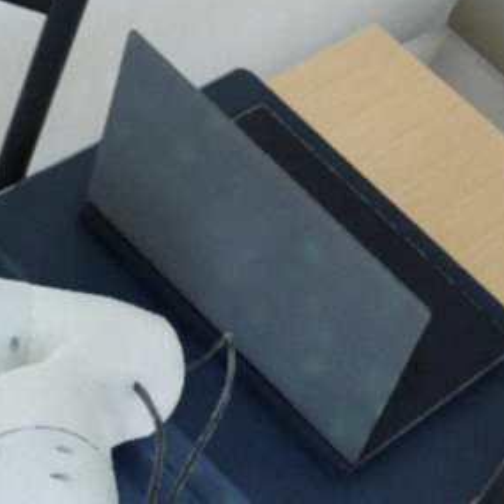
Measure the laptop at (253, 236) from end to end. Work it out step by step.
True span ≈ 40.6 cm
Endpoints: (112, 95), (429, 412)
Apparent span = √((429 − 112)² + (412 − 95)²) = 448 px
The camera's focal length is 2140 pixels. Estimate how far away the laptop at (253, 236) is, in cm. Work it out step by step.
Distance from the camera = focal length × true span ÷ apparent span = 2140 × 40.6 ÷ 448 = 193.9 cm
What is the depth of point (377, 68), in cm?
251.1
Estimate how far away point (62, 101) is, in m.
2.79
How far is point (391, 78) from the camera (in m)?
2.51
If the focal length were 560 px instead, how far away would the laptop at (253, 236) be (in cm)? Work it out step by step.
Distance from the camera = focal length × true span ÷ apparent span = 560 × 40.6 ÷ 448 = 50.8 cm
